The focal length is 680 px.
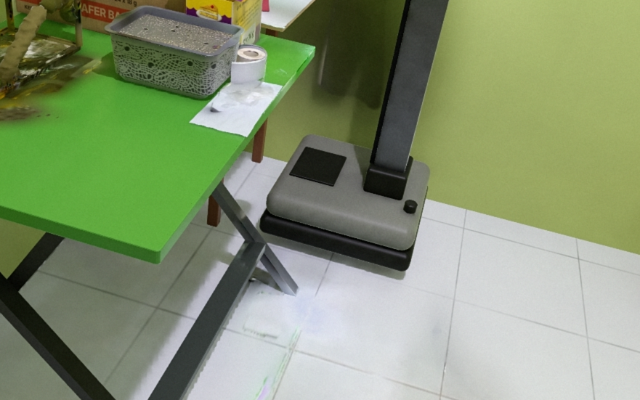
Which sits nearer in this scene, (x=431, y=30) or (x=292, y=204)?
(x=431, y=30)

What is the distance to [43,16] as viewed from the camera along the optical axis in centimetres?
125.6

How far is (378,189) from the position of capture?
2144 millimetres

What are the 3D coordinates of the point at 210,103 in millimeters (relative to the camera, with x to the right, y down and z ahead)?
(-220, -193, 1344)

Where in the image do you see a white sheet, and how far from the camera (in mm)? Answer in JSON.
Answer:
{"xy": [231, 101], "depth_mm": 1363}

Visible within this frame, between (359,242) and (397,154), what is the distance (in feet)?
0.97

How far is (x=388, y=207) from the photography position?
6.918 ft

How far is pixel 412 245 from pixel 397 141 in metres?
0.33

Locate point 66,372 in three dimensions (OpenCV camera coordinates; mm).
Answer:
(-478, 325, 1260)

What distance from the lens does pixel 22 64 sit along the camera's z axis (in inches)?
53.23

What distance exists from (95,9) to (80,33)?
0.360 ft

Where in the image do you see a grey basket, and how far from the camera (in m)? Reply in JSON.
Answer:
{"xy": [121, 24], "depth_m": 1.360}

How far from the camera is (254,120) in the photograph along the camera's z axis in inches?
51.56

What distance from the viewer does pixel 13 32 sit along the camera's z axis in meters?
1.48

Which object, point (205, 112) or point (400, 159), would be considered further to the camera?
point (400, 159)

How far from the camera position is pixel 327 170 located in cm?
222.1

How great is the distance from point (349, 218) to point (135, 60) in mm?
914

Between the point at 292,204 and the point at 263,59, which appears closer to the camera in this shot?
the point at 263,59

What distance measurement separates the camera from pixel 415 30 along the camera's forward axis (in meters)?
1.89
